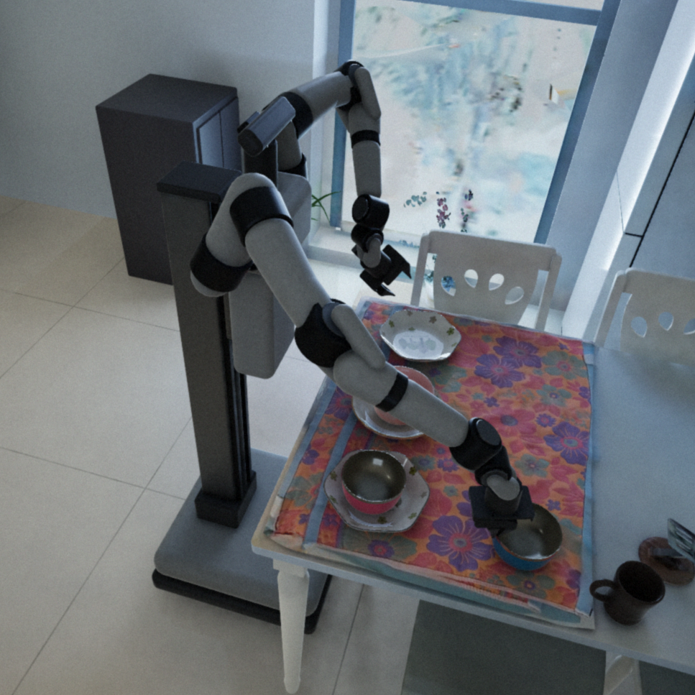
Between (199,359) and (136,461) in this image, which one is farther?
(136,461)

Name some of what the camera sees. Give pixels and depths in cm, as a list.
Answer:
- chair (515, 257): 171.1 cm
- white angular plate (410, 331): 163.3 cm
- dark mug (624, 606): 104.7 cm
- phone stand (674, 560): 117.8 cm
- metal bowl (369, 476): 125.0 cm

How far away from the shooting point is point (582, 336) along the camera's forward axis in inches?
92.86

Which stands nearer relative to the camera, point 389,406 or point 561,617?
point 389,406

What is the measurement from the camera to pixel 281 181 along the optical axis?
1.204 meters

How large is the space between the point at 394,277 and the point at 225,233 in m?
0.533

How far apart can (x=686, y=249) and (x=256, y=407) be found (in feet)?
5.199

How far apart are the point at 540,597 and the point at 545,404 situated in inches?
19.29

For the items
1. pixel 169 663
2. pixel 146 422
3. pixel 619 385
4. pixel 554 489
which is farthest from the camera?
pixel 146 422

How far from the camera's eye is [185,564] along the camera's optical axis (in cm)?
171.6

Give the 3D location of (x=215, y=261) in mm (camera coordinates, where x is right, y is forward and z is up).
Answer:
(-221, 1066, 143)

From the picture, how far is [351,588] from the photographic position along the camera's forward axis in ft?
6.229

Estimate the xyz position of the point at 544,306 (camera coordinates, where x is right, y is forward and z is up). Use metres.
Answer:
(0.537, 1.741, 0.112)

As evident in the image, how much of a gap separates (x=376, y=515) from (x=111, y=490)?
124.6 centimetres

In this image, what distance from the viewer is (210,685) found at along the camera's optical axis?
5.462 feet

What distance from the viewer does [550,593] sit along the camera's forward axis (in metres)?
1.104

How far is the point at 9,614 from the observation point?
1.773 metres

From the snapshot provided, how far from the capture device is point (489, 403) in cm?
145.8
